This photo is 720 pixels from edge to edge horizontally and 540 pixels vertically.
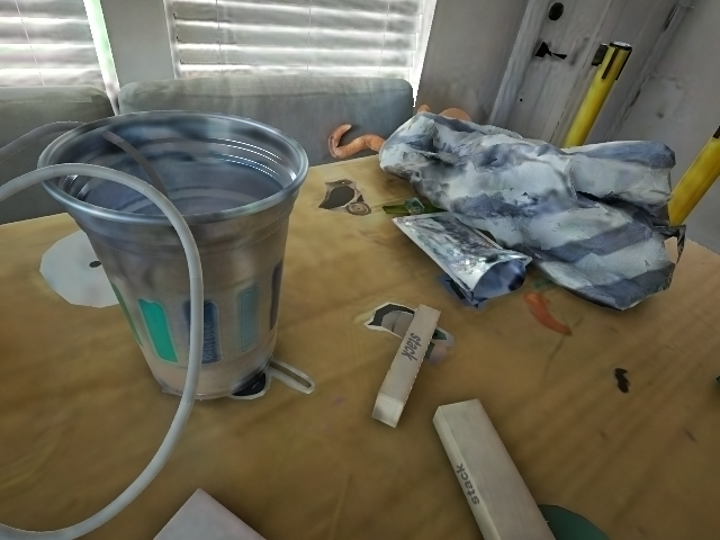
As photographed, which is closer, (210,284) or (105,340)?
(210,284)

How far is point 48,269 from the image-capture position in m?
0.28

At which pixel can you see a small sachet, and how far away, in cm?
[487, 264], 28.4 cm

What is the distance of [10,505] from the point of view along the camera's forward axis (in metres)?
0.17

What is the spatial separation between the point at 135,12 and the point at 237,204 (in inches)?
45.11

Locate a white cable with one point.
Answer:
(144, 188)

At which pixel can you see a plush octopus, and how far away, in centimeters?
[363, 141], 121.1 centimeters

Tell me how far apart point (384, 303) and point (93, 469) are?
0.19m

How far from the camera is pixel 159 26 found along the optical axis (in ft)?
3.56

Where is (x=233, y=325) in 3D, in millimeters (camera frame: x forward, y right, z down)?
(184, -57, 25)

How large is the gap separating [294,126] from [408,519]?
112.6 centimetres

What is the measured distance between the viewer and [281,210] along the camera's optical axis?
0.16 meters

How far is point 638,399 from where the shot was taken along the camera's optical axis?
25.7 centimetres

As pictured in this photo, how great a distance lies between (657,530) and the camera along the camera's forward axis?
0.649 ft

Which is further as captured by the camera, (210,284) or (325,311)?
(325,311)

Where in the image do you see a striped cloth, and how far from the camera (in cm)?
(575, 191), 31.2 cm

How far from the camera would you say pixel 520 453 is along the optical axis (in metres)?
0.22

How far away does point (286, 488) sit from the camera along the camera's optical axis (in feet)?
0.62

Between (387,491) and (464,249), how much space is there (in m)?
0.18

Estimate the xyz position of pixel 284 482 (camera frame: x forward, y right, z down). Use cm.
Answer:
(19.2, -3.6, 9.9)

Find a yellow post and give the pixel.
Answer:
(591,109)

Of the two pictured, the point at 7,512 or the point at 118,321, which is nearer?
the point at 7,512
